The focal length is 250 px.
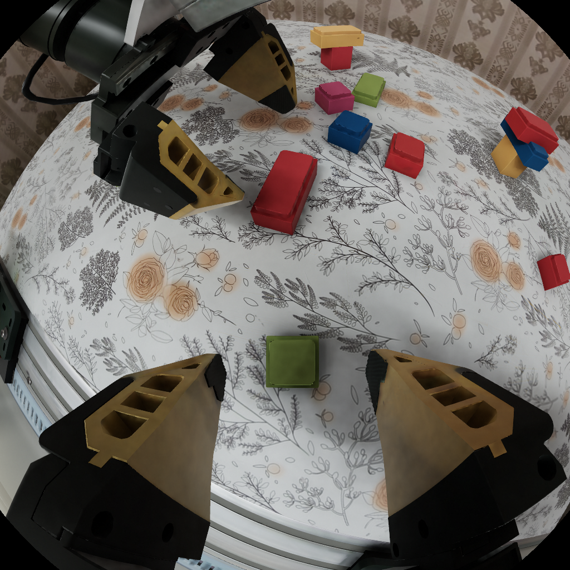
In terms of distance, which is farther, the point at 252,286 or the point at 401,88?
the point at 401,88

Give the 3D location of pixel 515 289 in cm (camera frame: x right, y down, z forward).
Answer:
(21.2, 0.4, 16.1)

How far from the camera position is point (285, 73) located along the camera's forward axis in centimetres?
13.8

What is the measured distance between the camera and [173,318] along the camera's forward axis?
17.6cm

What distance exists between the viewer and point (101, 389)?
163 millimetres

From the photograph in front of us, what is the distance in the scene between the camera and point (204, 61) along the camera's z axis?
0.284 m

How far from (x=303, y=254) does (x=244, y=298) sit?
0.053m

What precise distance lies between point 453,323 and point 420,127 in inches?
8.40

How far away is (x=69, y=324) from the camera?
7.12 inches

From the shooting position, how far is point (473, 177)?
192 millimetres

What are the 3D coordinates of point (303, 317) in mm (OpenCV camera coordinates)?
(12, 22, 170)

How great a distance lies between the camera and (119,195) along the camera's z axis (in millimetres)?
115

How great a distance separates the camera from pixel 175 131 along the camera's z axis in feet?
0.276

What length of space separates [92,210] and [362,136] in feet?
0.948

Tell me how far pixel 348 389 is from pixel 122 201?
0.878 feet

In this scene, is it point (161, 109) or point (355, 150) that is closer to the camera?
point (355, 150)

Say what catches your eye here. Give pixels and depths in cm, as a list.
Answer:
- long red toy brick (288, 201): 16.6 cm
- small red toy brick (343, 54): 22.4 cm
- small orange toy brick (507, 154): 17.1 cm

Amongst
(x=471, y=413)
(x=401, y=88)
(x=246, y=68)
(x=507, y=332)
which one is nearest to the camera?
(x=471, y=413)
